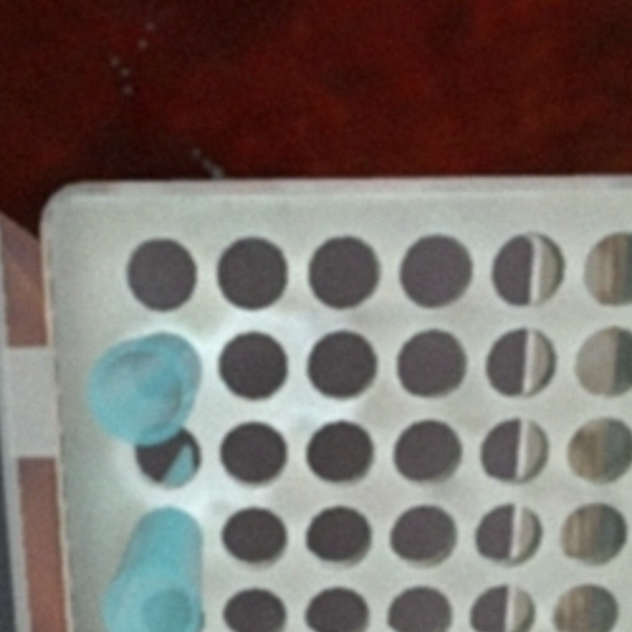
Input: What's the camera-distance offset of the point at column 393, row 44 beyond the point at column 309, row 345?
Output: 2.3 inches
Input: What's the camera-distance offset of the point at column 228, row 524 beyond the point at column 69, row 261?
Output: 2.3 inches
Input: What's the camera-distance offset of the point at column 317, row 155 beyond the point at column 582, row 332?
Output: 2.1 inches
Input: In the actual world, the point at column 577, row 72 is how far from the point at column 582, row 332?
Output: 3.0 inches
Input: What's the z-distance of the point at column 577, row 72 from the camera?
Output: 5.7 inches
